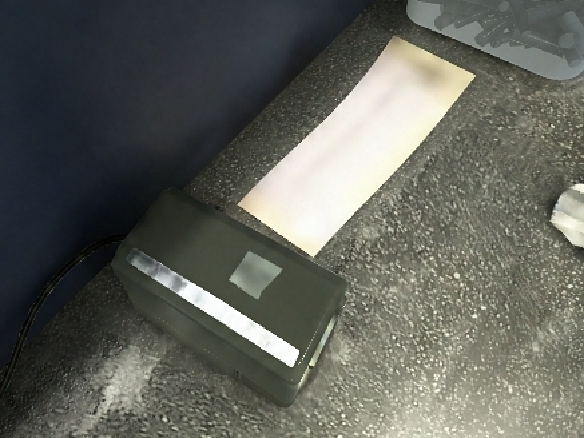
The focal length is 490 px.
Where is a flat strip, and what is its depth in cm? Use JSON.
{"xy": [373, 131], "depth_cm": 48.5}
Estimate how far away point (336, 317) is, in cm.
30.7
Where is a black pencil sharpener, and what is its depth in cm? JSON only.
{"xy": [183, 263], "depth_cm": 33.2}
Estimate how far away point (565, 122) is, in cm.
47.4
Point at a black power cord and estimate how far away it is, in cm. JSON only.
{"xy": [34, 311], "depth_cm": 37.7}
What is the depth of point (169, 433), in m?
0.38
